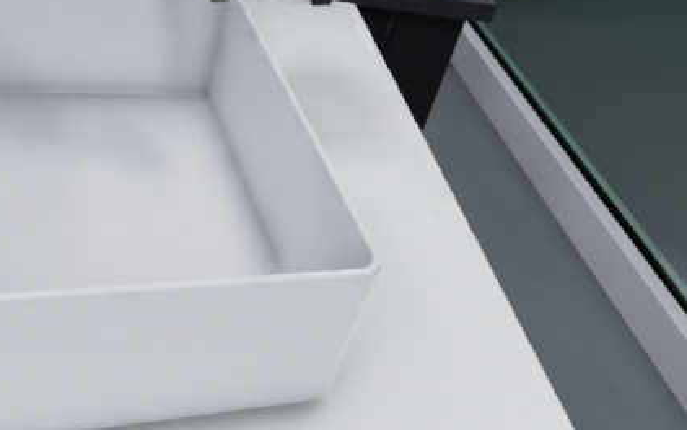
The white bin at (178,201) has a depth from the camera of 29.4 centimeters.
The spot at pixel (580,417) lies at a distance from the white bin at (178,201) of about 114.0 centimeters.
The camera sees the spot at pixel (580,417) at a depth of 131.1 centimeters.
